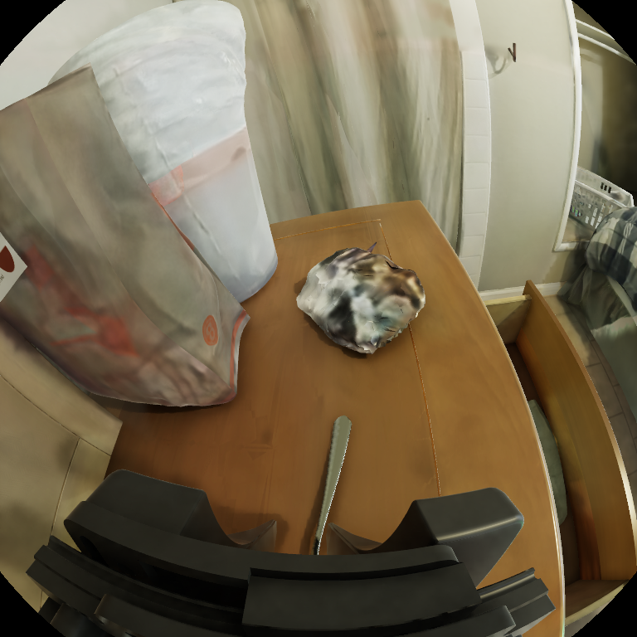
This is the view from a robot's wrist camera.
I'd like the distance from the camera to point (x=196, y=438). Answer in centimeters. Round it.
Answer: 21 cm.
Depth to the paper bag at (x=153, y=329), please. Answer in centimeters. Round it.
Answer: 18 cm.
Does point (x=271, y=6) appear closer to the camera than the crumpled wrapper at (x=354, y=297) in this picture? (Y/N)
Answer: N.
